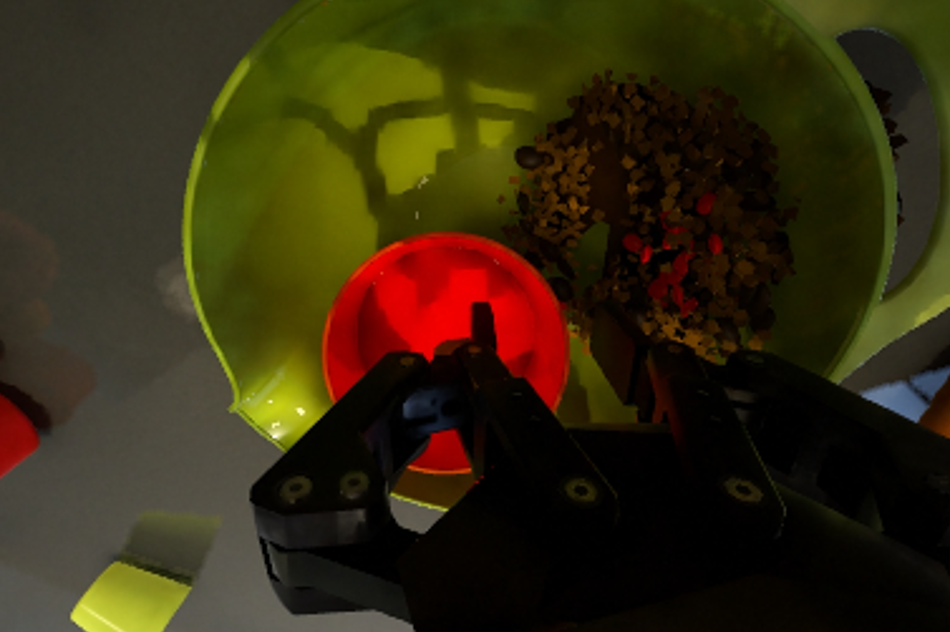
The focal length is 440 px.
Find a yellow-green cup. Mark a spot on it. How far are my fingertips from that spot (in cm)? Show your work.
Where the fingertips would meet: at (541, 322), depth: about 16.9 cm
Yellow-green cup: at (149, 600), depth: about 44.6 cm
Forward = object depth - fingertip depth = 44.6 - 16.9 = 27.7 cm
Right of the fingertips: about -33.2 cm
Down from the fingertips: about 27.9 cm
Distance = sqrt(forward^2 + right^2 + down^2) = sqrt(27.7^2 + (-33.2)^2 + 27.9^2) = 51.5 cm
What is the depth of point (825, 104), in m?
0.097
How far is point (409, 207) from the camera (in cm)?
19.6
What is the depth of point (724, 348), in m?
0.158
